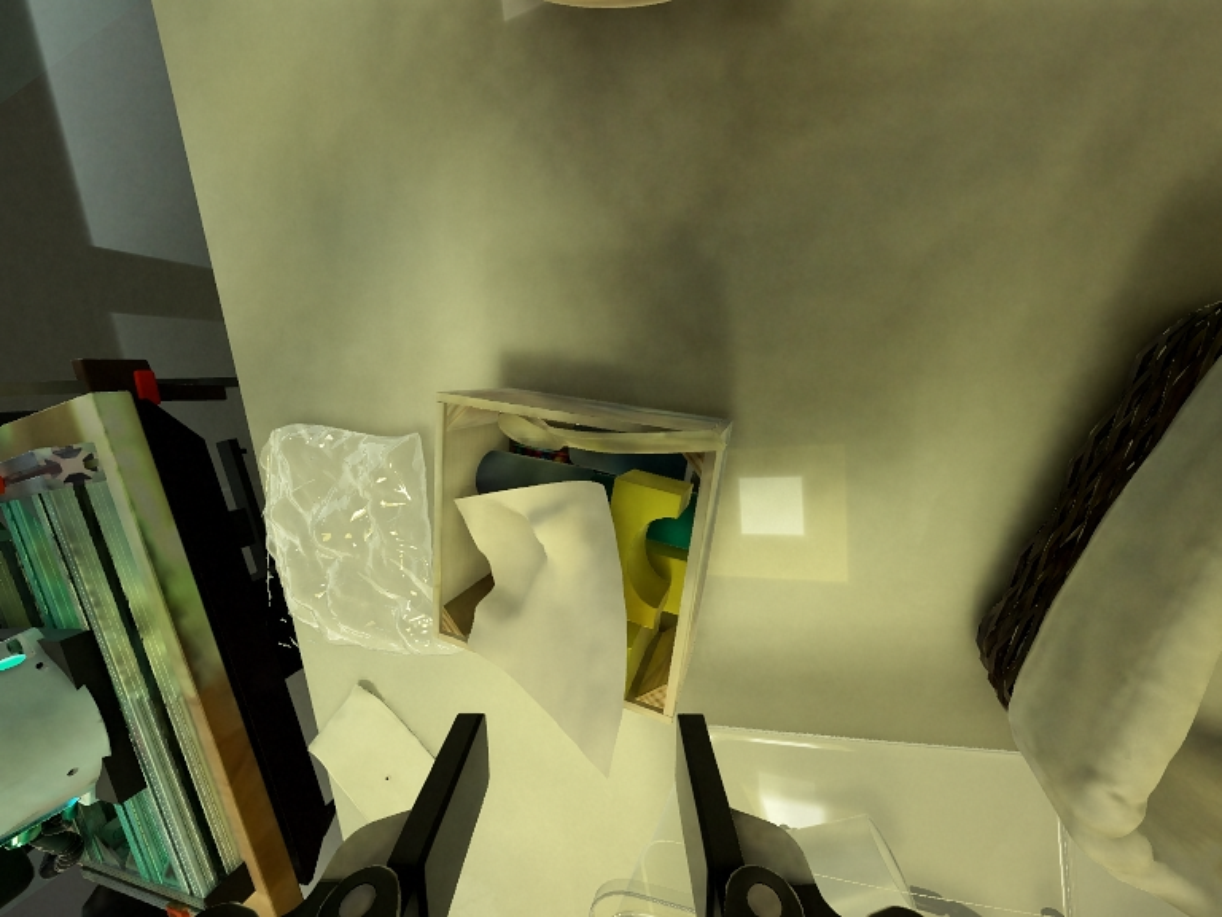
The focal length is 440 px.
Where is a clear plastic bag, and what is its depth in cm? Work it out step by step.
Pixel: (369, 588)
Opposite edges: (328, 427), (375, 650)
Size in the image = √((375 − 328)² + (650 − 427)²) = 228 px
True size ≈ 16.0 cm
Depth = focal length × true size / size in the image = 440 × 16.0 / 228 = 30.9 cm
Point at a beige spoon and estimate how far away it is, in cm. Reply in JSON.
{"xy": [675, 441], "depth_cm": 16.0}
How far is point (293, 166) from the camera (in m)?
0.292
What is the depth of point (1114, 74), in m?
0.158
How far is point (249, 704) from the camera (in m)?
0.491
